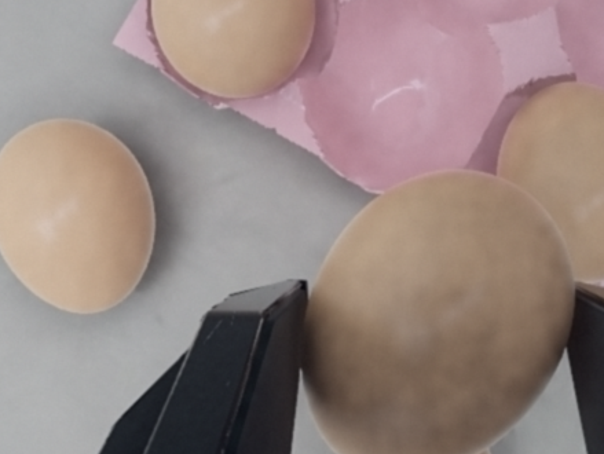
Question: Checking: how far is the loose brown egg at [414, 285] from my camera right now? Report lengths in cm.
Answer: In this image, the depth of the loose brown egg at [414, 285] is roughly 8.7 centimeters.

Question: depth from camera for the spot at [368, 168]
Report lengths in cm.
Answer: Measured from the camera, the spot at [368, 168] is 18.9 centimeters away.

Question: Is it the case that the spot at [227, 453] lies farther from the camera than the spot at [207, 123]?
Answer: nope

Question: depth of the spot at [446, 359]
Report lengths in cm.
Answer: The camera sees the spot at [446, 359] at a depth of 8.6 centimeters.

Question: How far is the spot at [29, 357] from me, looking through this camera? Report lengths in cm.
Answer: From where the picture was taken, the spot at [29, 357] is about 20.7 centimeters away.

